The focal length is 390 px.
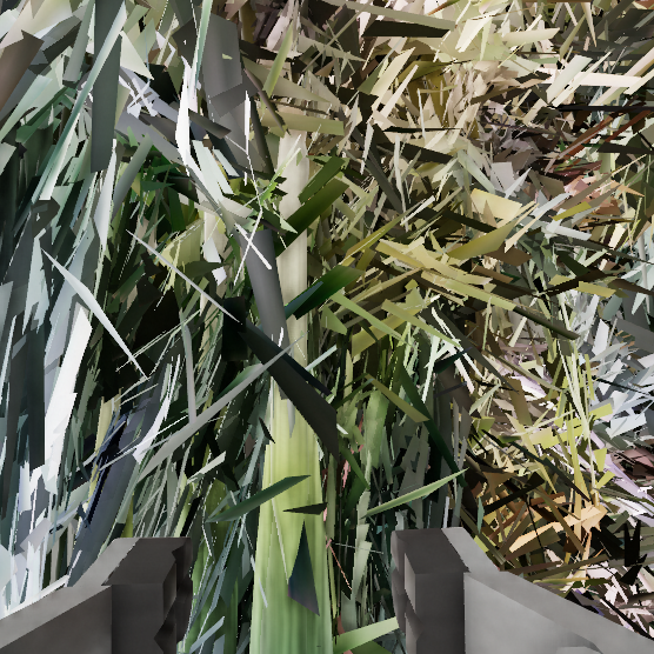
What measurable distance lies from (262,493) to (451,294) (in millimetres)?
126

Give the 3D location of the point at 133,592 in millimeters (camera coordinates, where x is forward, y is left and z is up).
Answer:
(63, 32, -43)

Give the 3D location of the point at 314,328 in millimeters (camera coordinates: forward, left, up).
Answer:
(253, 8, -1)

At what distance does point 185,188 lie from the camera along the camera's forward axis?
21.9cm

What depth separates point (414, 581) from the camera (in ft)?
0.220

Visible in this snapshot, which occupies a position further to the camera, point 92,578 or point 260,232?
point 260,232

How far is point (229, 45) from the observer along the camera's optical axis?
196 mm

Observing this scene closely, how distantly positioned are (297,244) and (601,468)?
9.12 inches

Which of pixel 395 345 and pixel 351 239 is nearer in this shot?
pixel 395 345

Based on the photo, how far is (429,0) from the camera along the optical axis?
0.314 meters

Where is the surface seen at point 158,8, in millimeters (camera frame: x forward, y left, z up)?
(287, 130, 245)

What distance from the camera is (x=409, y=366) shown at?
28.2cm

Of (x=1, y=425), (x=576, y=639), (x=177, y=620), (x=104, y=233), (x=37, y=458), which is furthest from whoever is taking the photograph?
(x=1, y=425)

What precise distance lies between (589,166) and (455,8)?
17.3cm

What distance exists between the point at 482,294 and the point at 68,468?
231mm

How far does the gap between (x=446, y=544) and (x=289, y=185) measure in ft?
0.695

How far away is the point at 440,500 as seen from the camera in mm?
268

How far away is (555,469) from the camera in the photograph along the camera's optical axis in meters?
0.258

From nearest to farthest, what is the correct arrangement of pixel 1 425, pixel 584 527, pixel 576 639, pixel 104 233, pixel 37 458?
pixel 576 639 → pixel 104 233 → pixel 37 458 → pixel 1 425 → pixel 584 527

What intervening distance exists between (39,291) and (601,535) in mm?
342

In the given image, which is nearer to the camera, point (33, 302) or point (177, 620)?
point (177, 620)

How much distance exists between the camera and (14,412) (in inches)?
7.29

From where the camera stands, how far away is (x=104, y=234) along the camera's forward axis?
13.2 cm
